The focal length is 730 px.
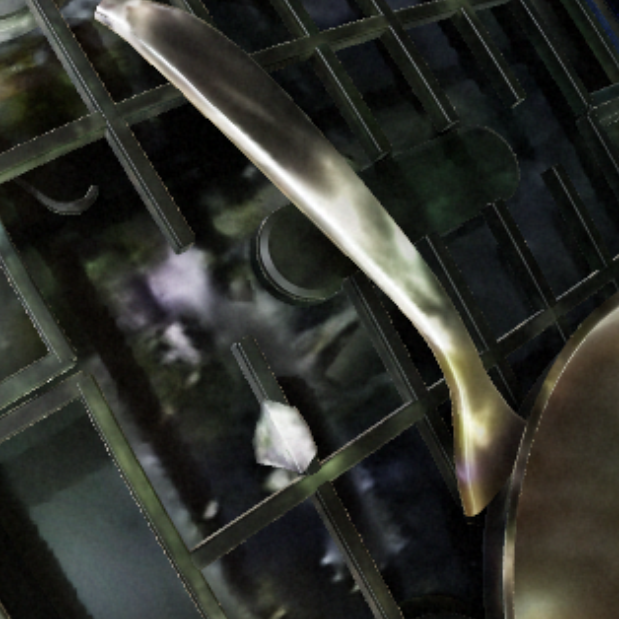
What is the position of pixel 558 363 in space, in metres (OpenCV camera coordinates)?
(0.095, 0.019, 0.269)

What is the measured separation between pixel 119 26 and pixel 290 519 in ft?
0.729

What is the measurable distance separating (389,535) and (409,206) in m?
0.163

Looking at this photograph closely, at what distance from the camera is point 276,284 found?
1.094ft

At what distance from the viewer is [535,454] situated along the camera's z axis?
1.036 ft

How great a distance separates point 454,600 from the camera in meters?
0.340

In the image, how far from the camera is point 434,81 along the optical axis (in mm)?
343

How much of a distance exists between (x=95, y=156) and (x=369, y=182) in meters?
0.133

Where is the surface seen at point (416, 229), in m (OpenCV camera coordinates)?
(0.054, -0.041, 0.365)

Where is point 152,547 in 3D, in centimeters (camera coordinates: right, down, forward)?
(-6.8, 10.0, 29.6)

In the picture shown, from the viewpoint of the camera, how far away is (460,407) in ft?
0.806

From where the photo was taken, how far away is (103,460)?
0.976 ft

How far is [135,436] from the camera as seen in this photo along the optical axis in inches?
12.00

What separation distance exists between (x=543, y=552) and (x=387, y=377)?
11.3 centimetres

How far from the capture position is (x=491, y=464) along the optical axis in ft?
0.843

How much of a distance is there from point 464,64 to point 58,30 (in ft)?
0.803

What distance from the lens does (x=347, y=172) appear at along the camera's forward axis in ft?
0.726
